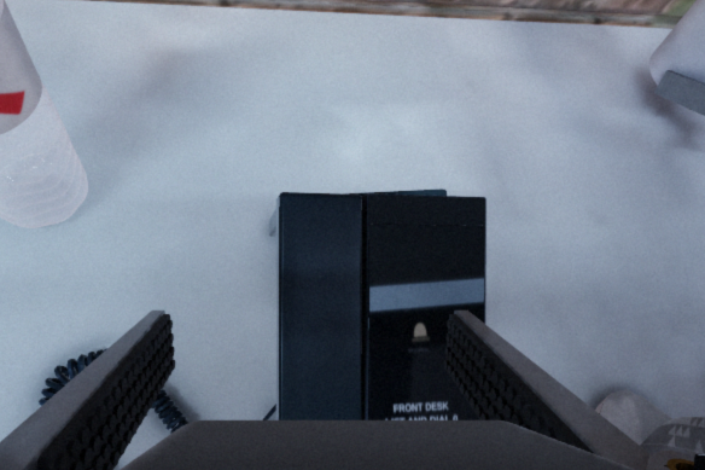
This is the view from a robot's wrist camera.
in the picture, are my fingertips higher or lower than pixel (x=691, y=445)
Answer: higher
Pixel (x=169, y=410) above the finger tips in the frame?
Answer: no
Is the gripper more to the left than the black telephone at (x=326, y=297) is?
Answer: yes
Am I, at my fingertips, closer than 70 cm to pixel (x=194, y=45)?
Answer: yes
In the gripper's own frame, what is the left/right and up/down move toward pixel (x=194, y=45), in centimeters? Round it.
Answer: 10 cm to the left, 16 cm up
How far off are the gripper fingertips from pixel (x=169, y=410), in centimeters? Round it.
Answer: around 14 cm
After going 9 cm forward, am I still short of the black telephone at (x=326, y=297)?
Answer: no
